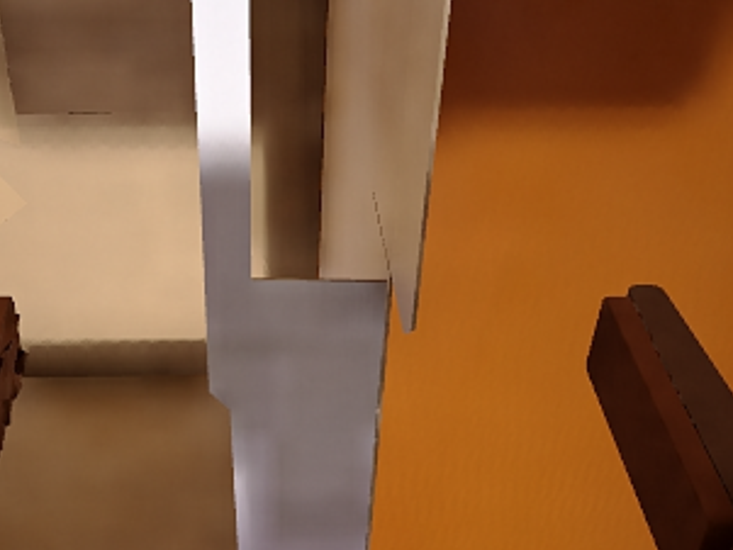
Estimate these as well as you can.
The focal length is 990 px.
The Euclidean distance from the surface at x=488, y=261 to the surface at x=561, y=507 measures 10.8 cm.
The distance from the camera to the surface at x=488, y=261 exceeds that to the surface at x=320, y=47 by 5.1 cm.
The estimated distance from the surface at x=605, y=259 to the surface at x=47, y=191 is 14.8 cm.
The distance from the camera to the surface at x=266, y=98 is 22.5 cm.
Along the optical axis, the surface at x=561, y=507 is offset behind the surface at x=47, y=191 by 10.3 cm.
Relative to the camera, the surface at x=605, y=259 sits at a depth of 27.5 cm.
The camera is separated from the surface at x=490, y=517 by 33.4 cm.
